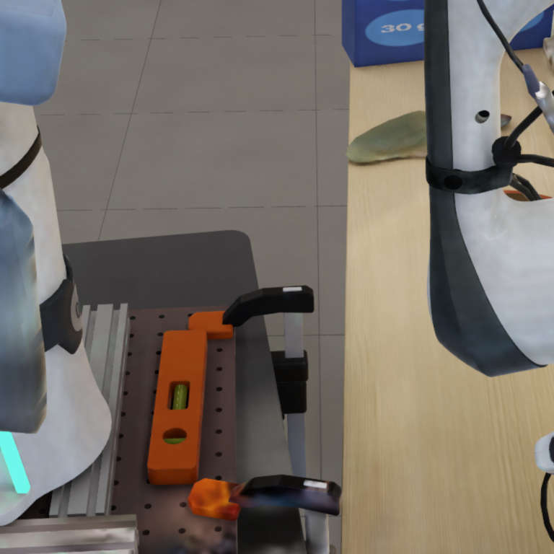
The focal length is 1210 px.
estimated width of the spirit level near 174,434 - 0.038 m
